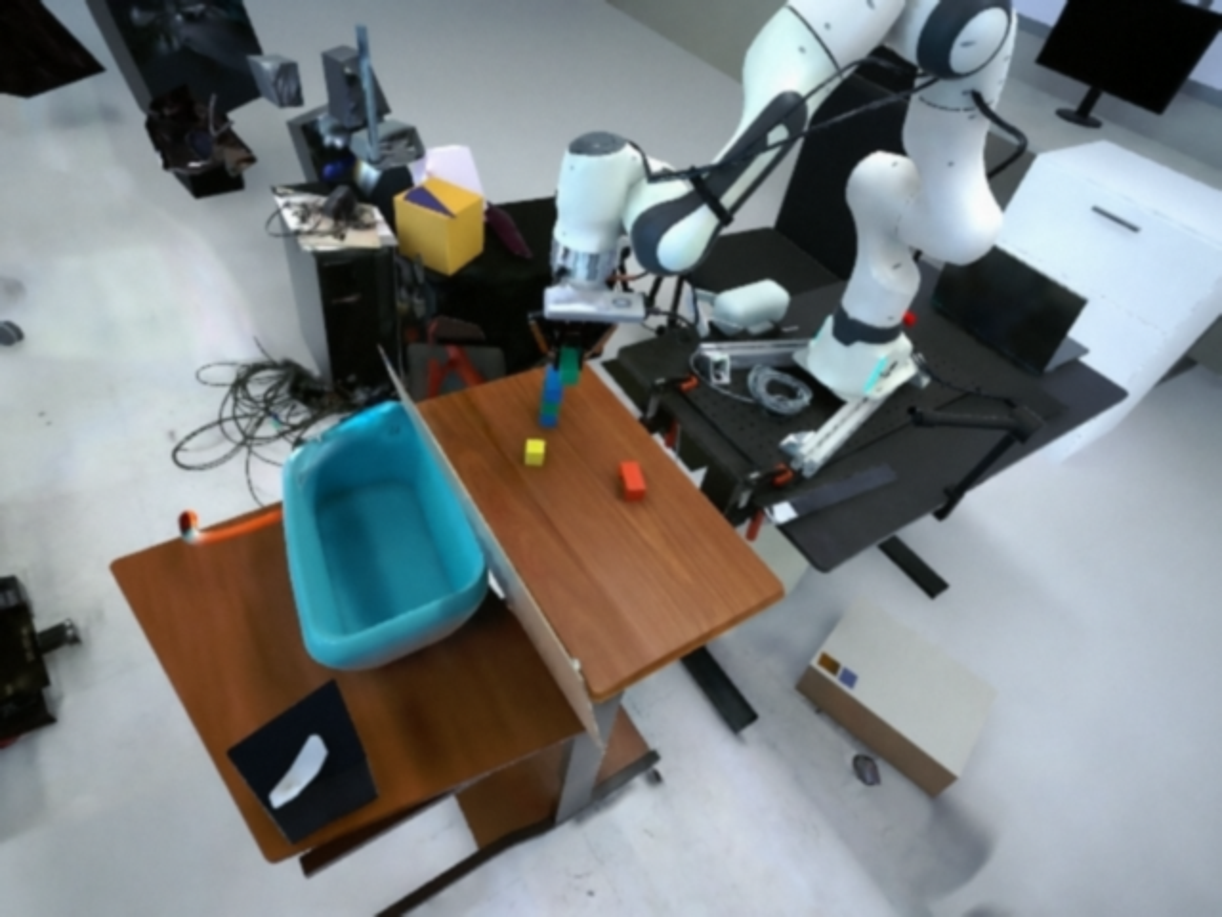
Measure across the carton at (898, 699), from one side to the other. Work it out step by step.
True span ≈ 30.3 cm
Edges: (866, 744), (936, 647)
Apparent span = sqrt((936 - 866)^2 + (744 - 647)^2) = 120 px
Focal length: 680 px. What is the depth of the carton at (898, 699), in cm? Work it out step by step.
Distance from the camera = focal length * true span / apparent span = 680 * 30.3 / 120 = 171.7 cm
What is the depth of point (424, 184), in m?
2.02
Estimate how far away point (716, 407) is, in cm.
126.5
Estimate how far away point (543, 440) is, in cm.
114.6
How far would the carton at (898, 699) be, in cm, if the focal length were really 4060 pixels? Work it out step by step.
Distance from the camera = focal length * true span / apparent span = 4060 * 30.3 / 120 = 1025.2 cm
